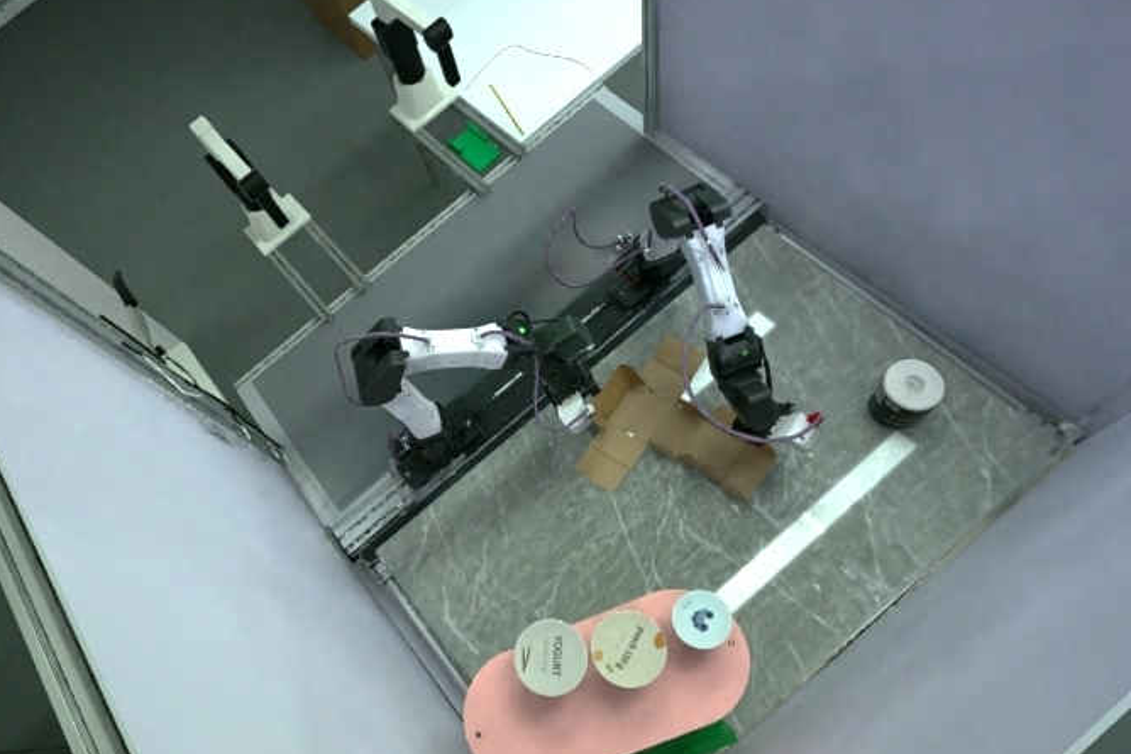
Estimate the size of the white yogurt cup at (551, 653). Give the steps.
Actual size ≈ 9.6 cm
Endpoints: (551, 618), (551, 696)
Size in pixels = 696 - 618 = 78 px
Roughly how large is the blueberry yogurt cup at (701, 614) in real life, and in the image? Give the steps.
Actual size ≈ 7.3 cm
Endpoints: (701, 589), (701, 648)
Size in pixels = 648 - 589 = 59 px
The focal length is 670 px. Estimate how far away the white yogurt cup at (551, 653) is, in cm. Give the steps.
Depth = focal length × actual size / size in pixels = 670 × 9.6 / 78 = 82.5 cm
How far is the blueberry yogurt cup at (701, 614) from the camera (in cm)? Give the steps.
Depth = focal length × actual size / size in pixels = 670 × 7.3 / 59 = 82.9 cm
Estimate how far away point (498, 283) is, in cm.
159.3
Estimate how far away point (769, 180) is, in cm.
143.7
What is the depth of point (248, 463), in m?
1.375
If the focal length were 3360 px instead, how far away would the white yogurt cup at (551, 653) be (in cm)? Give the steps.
Depth = focal length × actual size / size in pixels = 3360 × 9.6 / 78 = 413.5 cm
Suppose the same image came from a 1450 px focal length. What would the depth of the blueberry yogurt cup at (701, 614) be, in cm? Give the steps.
Depth = focal length × actual size / size in pixels = 1450 × 7.3 / 59 = 179.4 cm
